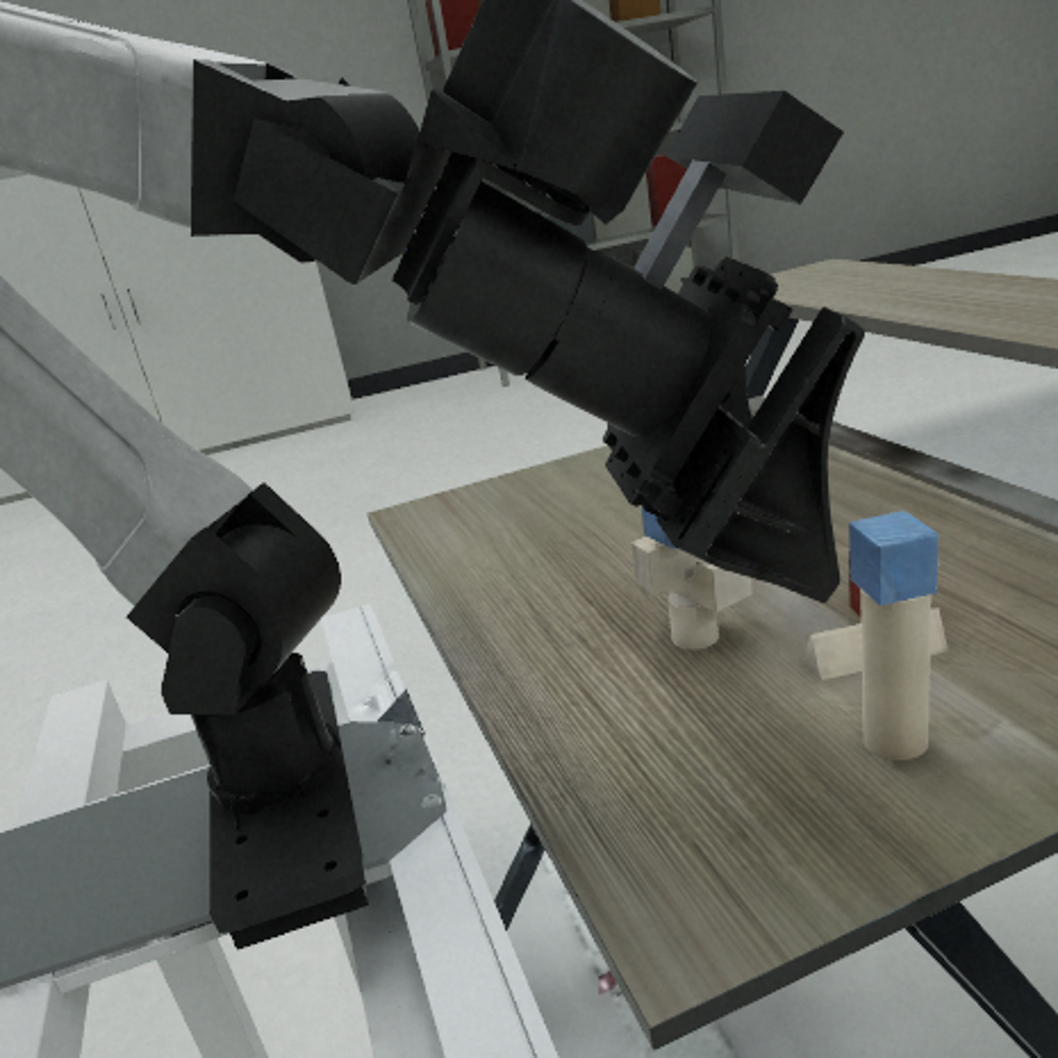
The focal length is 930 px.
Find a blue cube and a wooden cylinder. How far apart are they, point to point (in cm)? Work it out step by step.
Blue cube: pixel (899, 538), depth ~ 40.0 cm
Wooden cylinder: pixel (692, 622), depth ~ 56.4 cm
Difference in the image plane ~ 7.5 cm
Depth difference = 56.4 - 40.0 = 16.4 cm
Straight-line distance = sqrt(difference in the image plane**2 + depth difference**2) = sqrt(7.5**2 + 16.4**2) = 18.0 cm
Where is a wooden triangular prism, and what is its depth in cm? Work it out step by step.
Location: (847, 658)
Edge pixels: (830, 630), (840, 675)
Apparent size = sqrt((840 - 830)**2 + (675 - 630)**2) = 46 px
Actual size ~ 2.6 cm
Depth = focal length * actual size / apparent size = 930 * 2.6 / 46 = 52.6 cm
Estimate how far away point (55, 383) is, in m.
0.403
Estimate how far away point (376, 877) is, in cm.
46.2
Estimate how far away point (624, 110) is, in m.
0.292
